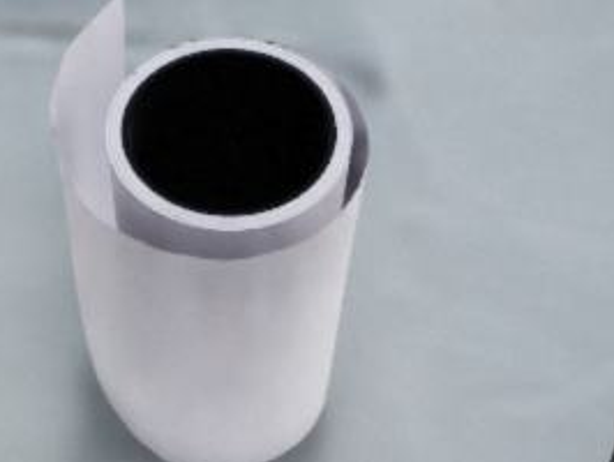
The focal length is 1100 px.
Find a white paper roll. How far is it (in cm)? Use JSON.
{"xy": [268, 148], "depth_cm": 14.2}
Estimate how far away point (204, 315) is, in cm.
12.1
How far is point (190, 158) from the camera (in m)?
0.145
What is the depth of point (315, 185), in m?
0.118
